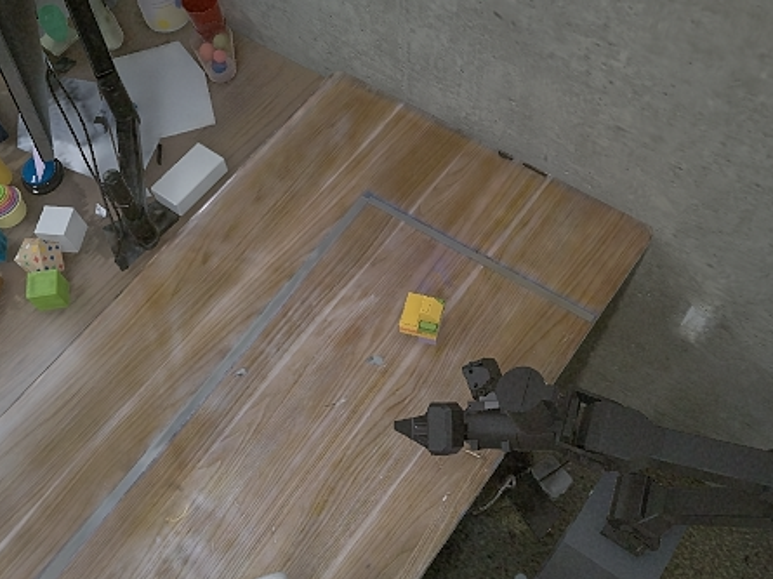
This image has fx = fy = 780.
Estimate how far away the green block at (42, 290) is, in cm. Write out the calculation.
Physical span ≈ 7.7 cm
Edge pixels: (26, 290), (69, 290)
Span in the image = 69 - 26 = 43 px
Distance from the camera = focal length · physical span / span in the image = 780 · 7.7 / 43 = 139.7 cm
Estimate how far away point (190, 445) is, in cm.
129.9
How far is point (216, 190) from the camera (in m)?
1.607
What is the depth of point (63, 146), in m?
1.693
